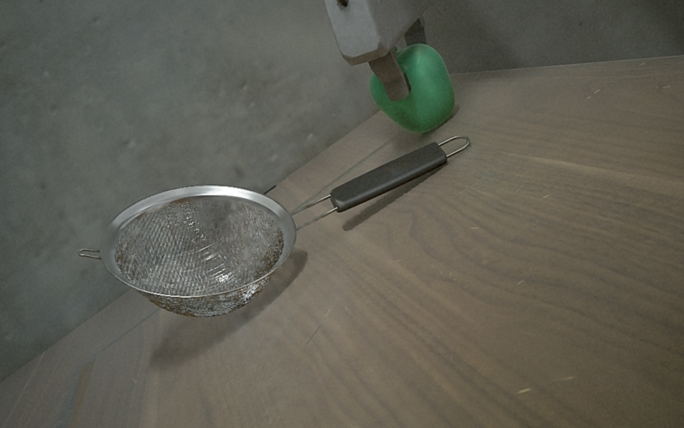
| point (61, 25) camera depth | 108.3 cm |
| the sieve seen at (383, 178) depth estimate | 70.2 cm |
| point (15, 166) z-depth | 109.2 cm |
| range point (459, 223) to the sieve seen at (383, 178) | 15.6 cm |
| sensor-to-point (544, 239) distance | 45.0 cm |
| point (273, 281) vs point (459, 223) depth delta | 15.9 cm |
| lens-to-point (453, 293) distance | 46.1 cm |
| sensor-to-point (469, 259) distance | 49.0 cm |
